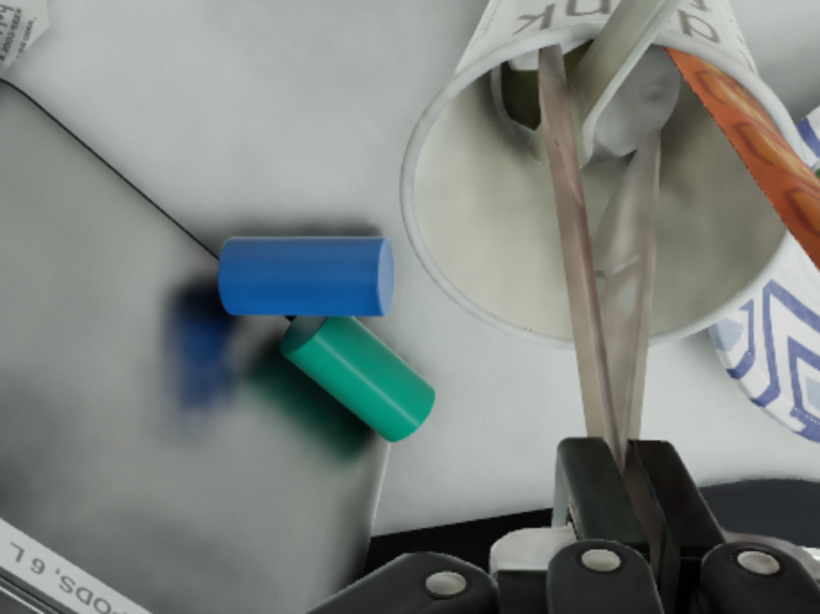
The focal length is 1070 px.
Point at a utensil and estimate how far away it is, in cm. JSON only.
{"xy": [554, 115], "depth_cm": 21.7}
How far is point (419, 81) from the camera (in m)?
0.36
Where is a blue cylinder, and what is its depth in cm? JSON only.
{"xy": [353, 276], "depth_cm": 38.3}
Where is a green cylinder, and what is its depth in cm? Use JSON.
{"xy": [378, 391], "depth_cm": 42.0}
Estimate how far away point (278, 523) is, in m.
0.38
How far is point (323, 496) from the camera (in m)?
0.41
